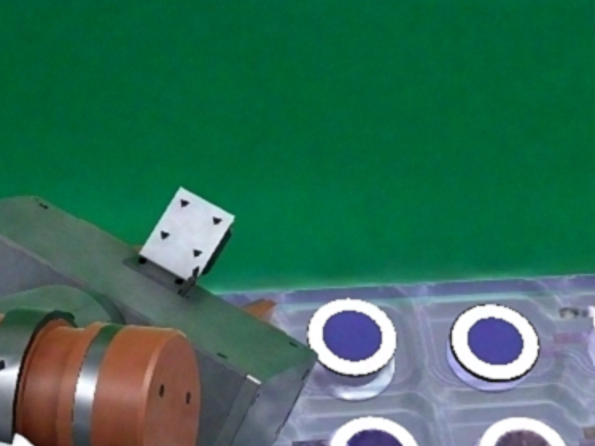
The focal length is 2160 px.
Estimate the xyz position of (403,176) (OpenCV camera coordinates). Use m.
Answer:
(0.055, -0.024, 1.122)

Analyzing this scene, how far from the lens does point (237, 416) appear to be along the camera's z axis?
0.822 m

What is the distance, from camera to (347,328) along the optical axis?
102.3cm

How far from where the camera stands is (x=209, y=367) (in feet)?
2.703

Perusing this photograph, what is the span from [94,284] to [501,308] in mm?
268

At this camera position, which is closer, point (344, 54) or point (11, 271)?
point (11, 271)

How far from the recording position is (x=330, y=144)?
1.129 m

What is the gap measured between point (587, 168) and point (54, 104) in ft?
0.920

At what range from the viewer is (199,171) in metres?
1.109

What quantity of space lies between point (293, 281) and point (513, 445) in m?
0.148

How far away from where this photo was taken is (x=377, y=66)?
1.163 metres

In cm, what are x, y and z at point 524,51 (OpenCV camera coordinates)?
(12.3, -9.3, 118.0)

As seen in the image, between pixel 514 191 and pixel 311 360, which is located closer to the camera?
pixel 311 360

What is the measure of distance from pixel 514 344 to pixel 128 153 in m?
0.227

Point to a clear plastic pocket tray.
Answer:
(439, 405)

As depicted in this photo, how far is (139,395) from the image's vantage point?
25.83 inches

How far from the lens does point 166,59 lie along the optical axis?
115.0 cm

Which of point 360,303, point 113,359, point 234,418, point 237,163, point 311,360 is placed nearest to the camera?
point 113,359
